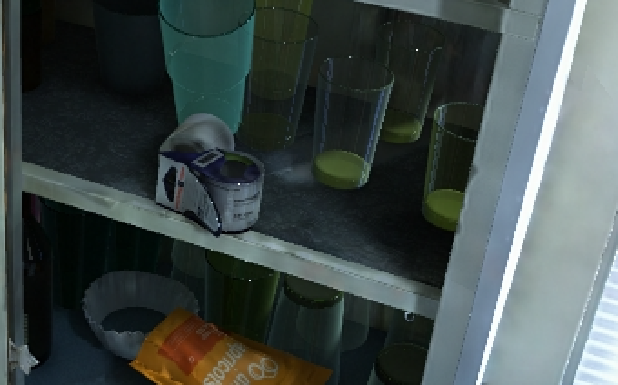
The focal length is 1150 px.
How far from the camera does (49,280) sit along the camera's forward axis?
123.1 centimetres

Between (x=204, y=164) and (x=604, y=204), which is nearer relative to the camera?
(x=204, y=164)

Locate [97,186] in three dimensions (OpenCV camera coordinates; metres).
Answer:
(-0.195, -0.006, 1.057)

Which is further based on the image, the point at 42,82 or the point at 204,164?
the point at 42,82

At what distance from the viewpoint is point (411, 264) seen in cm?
101.8

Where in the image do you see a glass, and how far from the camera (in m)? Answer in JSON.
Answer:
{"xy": [269, 118], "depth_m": 1.123}

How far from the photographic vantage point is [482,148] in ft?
2.854

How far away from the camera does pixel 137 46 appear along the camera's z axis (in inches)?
45.90

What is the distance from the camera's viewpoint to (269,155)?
1141 mm

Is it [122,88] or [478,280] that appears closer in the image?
[478,280]

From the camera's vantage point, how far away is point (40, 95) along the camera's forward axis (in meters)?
1.182

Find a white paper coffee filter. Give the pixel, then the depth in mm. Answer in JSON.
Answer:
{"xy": [155, 287], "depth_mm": 1382}

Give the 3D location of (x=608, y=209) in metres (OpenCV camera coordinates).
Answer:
(0.312, 0.018, 1.217)

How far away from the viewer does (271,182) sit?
3.609 ft

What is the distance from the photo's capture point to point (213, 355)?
4.001 ft

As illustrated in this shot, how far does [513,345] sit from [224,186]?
503 mm

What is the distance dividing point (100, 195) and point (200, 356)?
0.820 ft

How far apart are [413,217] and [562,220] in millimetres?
233

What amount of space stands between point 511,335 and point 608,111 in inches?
12.26

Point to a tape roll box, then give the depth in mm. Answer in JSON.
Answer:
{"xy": [206, 198], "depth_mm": 994}
